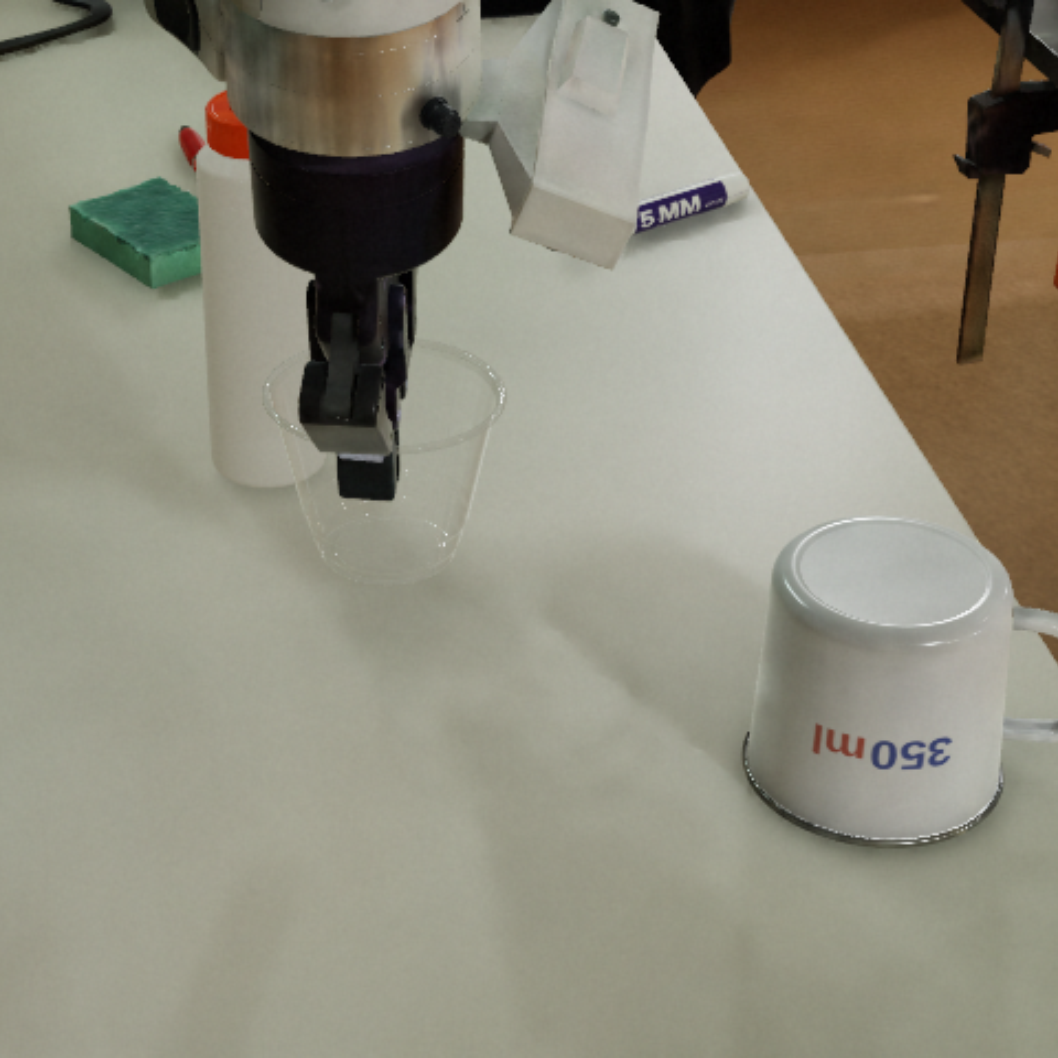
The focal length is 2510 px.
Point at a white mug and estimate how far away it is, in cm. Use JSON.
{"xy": [851, 743], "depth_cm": 89.3}
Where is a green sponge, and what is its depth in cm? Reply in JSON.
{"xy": [155, 252], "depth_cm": 128.9}
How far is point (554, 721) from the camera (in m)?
0.976
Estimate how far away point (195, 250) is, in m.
1.302
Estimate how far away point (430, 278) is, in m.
1.308
